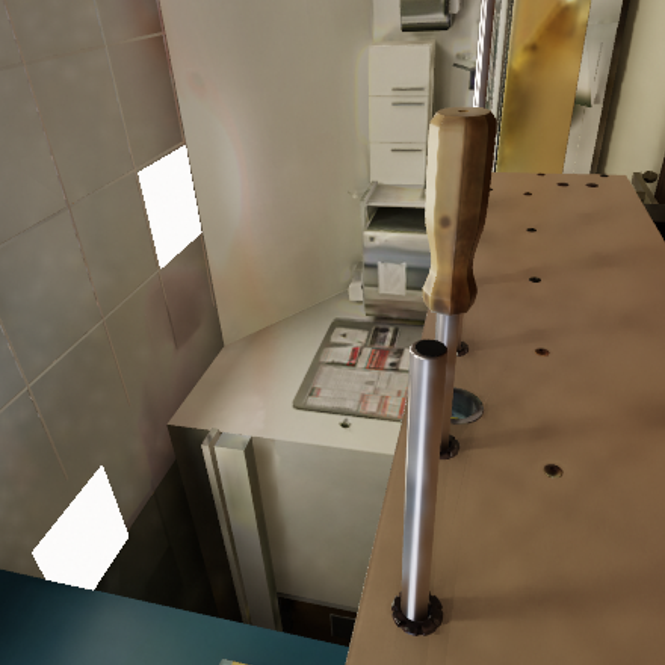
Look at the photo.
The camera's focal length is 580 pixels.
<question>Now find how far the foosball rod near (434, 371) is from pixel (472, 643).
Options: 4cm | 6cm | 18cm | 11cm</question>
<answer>18cm</answer>
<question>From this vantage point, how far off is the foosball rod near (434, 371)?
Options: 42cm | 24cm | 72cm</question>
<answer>24cm</answer>
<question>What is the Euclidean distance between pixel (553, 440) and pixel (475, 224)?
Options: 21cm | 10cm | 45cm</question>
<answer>21cm</answer>
